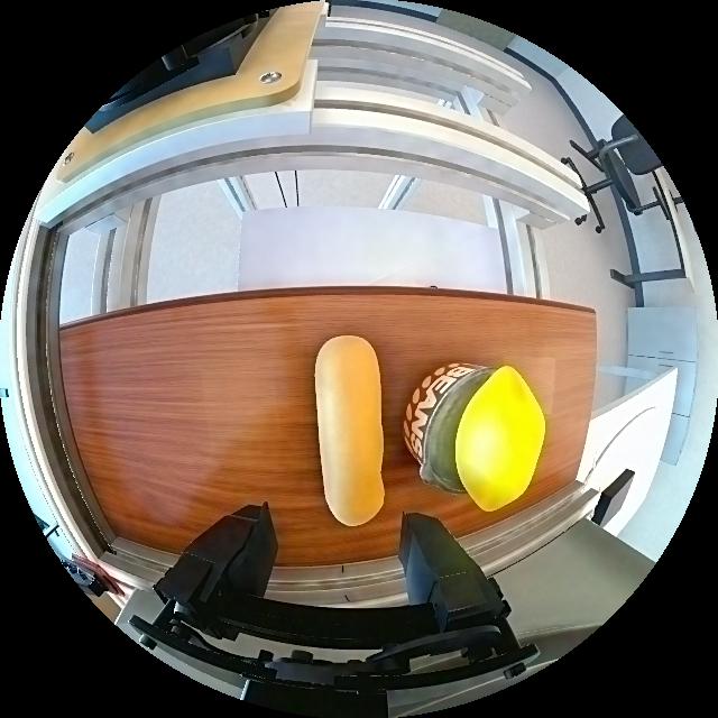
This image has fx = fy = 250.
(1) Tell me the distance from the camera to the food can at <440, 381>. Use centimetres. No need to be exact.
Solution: roughly 11 cm
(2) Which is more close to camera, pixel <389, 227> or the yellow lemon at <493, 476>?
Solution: the yellow lemon at <493, 476>
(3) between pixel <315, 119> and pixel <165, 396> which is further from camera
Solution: pixel <165, 396>
